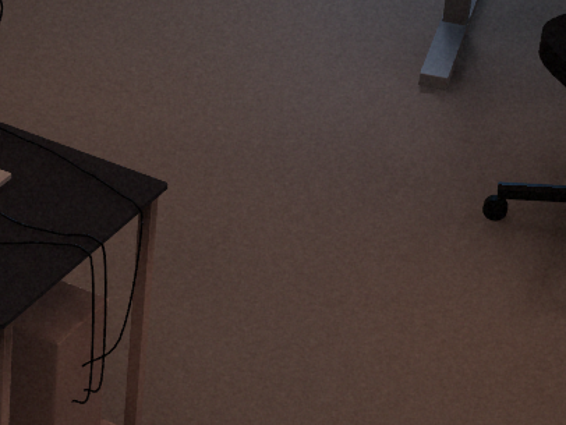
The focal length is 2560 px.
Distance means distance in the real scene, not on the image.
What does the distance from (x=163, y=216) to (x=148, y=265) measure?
1169 mm

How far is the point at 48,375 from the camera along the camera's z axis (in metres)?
4.42

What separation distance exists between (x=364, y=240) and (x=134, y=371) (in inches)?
45.34

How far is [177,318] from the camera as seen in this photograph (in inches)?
211.69

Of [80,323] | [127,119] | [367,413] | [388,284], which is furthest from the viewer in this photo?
[127,119]

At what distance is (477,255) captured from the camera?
5.69 m

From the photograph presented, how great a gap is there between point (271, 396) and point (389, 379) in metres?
0.26

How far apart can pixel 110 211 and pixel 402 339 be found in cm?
117.4

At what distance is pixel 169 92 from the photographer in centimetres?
617.8

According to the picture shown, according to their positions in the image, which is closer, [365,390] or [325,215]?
[365,390]

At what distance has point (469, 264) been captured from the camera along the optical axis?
5.66 meters

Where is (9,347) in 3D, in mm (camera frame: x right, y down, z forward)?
(-444, 219, 4145)

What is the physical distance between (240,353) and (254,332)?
84mm

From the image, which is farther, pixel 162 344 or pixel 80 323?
pixel 162 344

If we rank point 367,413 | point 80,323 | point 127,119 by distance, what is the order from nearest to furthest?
point 80,323
point 367,413
point 127,119

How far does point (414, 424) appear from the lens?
513.8 cm

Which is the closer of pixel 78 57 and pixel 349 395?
pixel 349 395

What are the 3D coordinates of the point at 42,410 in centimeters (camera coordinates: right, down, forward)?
(-42.0, 34.5, 446.5)

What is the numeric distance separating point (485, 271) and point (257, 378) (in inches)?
26.88

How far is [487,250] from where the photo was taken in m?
5.71

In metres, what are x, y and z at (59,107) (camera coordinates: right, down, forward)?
(-0.530, -0.248, 6.069)

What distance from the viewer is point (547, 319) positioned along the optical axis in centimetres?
549.8

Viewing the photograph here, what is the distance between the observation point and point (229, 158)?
19.505 feet
